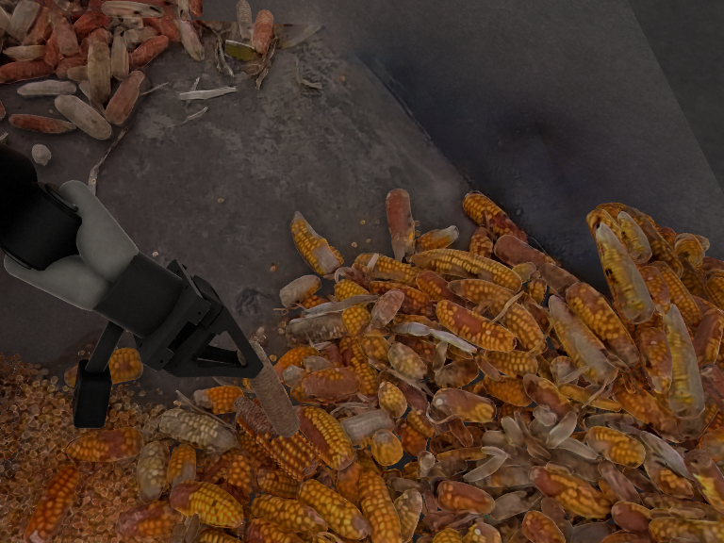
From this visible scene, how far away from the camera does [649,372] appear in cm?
66.2

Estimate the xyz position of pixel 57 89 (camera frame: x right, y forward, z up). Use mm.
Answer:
(-425, 878, 255)

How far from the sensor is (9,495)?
0.64 m

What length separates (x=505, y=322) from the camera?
737 millimetres

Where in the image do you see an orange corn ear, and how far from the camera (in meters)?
[50, 510], 0.623 meters

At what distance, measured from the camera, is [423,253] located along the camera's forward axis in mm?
803

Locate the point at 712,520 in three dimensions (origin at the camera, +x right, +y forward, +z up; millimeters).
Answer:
(357, 641, -254)

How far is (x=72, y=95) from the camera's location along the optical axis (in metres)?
0.86

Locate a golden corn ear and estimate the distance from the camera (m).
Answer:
[343,523], 0.622 m

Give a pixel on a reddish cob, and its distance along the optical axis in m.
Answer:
[46, 126], 0.849 m

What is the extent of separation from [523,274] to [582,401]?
166mm

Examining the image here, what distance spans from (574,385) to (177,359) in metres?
0.45

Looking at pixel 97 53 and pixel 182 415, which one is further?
pixel 97 53

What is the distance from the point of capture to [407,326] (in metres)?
0.72

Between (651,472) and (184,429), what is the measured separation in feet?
1.66

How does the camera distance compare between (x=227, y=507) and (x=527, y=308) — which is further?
(x=527, y=308)

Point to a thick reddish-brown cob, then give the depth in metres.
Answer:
[124,107], 0.869 metres

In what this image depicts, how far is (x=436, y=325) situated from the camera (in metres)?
0.74

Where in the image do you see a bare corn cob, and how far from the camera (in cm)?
(285, 423), 58.2 cm

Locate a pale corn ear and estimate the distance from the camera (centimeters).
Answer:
(153, 456), 65.8 centimeters

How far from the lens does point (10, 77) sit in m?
0.88

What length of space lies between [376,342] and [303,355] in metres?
0.09

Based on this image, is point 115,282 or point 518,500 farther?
point 518,500
